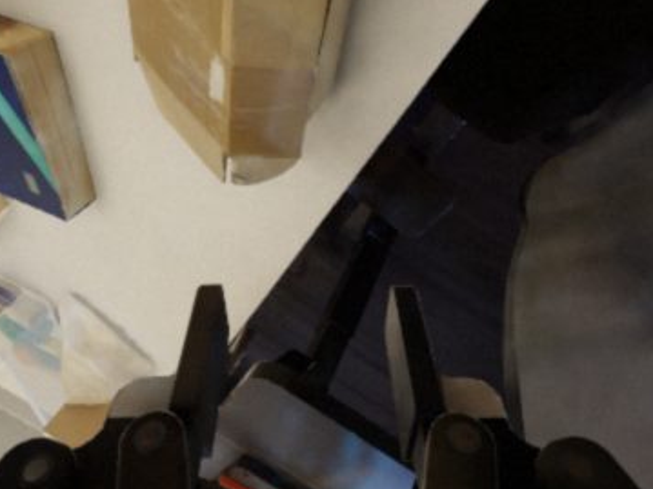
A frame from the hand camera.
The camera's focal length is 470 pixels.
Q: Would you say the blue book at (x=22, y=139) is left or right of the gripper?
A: Left
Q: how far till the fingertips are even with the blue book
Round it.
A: 30 centimeters
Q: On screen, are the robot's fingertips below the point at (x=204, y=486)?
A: No
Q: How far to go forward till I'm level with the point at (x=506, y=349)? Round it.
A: 16 centimeters
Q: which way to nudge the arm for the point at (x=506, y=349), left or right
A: Right
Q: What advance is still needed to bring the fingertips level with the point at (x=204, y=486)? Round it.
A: 11 centimeters
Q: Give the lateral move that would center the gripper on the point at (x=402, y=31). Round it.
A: 6 centimeters right
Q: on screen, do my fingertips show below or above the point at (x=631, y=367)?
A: Above
